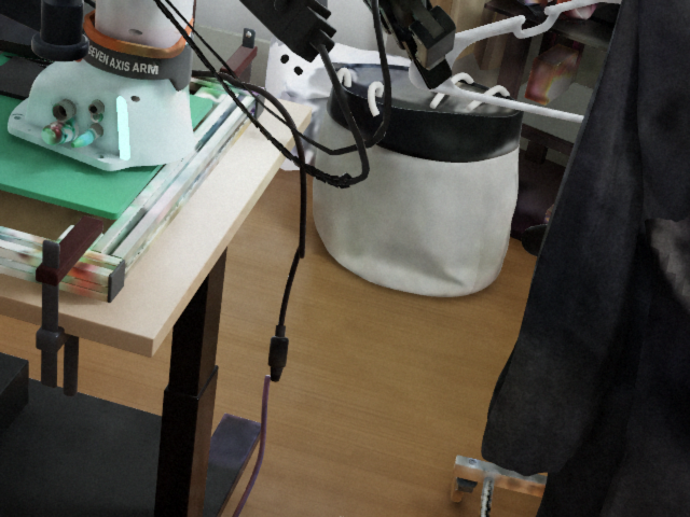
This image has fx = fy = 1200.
Q1. The point at <557, 255>: more than 2 m from the lens or not? Return a boolean.
A1. false

Q2. The point at <391, 304>: more than 1 m from the lens or not? Return a boolean.
A2. true

Q3. The point at <577, 381>: more than 2 m from the lens or not? Return a boolean.
A3. false

Q4. The point at <649, 339>: more than 0.52 m from the lens or not? Return a boolean.
A4. true

Q5. The point at <488, 141>: more than 1.3 m from the lens or not? Return a boolean.
A5. true

Q6. The point at <175, 266>: more than 2.4 m from the lens or not? Return a boolean.
A6. false

Q7. depth from camera for the point at <281, 112>
Answer in meters. Leave out the unit.
A7. 1.62

Q8. In the actual world, the point at <649, 339> is how far from the point at <577, 381> in meters? Leave out the unit.
A8. 0.07

